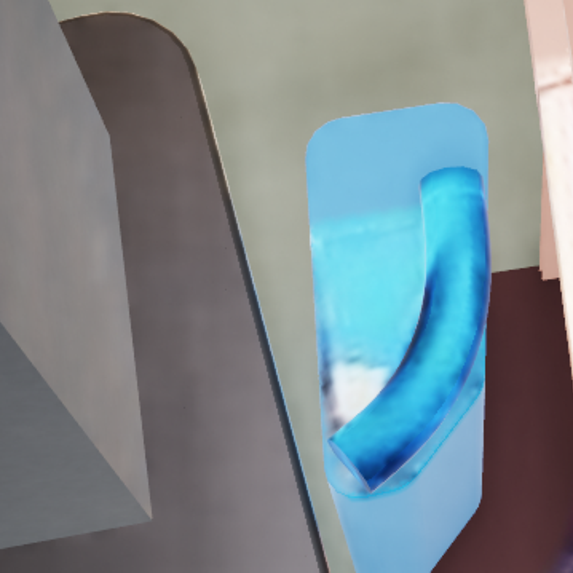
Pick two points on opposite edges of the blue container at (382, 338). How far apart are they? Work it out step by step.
Physical size ~ 7.7 cm
Edges: (316, 340), (485, 336)
Size in pixels = sqrt((485 - 316)**2 + (340 - 336)**2) = 169 px
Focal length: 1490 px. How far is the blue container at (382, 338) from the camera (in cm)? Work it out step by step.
Depth = focal length * physical size / size in pixels = 1490 * 7.7 / 169 = 67.9 cm
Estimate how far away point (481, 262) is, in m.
0.660
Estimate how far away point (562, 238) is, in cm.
57.5
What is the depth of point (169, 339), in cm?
71.4
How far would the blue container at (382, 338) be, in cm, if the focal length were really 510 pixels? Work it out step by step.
Depth = focal length * physical size / size in pixels = 510 * 7.7 / 169 = 23.2 cm
